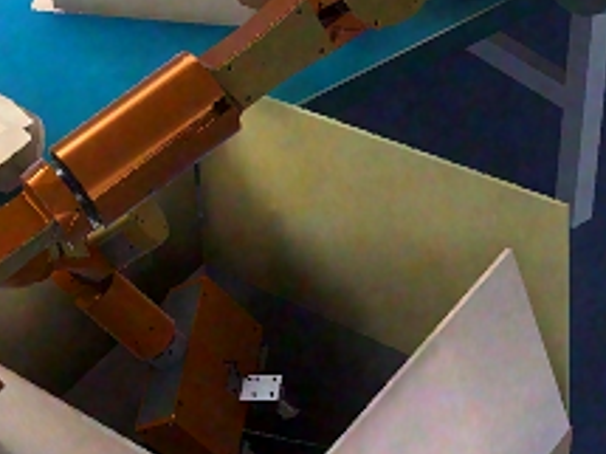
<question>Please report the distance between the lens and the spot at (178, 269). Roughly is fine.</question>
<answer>184 cm</answer>
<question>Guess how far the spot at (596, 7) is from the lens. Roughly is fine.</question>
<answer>147 cm</answer>
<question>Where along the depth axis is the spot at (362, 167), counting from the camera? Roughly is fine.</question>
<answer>168 cm</answer>
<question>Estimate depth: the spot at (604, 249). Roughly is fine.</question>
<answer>302 cm</answer>
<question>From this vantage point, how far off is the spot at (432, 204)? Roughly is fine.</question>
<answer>166 cm</answer>
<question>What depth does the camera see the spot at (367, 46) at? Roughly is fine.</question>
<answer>204 cm</answer>
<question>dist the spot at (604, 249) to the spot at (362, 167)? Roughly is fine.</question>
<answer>140 cm</answer>
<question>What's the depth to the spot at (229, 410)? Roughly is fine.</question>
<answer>168 cm</answer>
